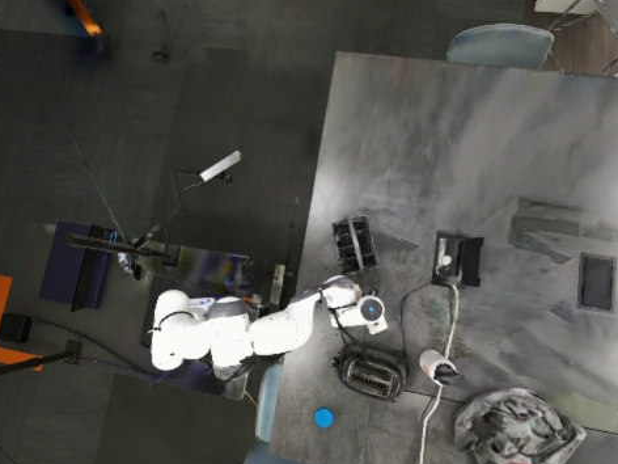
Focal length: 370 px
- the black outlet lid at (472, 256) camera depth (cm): 151
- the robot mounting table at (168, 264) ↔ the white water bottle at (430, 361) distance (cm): 117
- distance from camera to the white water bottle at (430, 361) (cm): 136
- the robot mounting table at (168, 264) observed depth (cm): 166
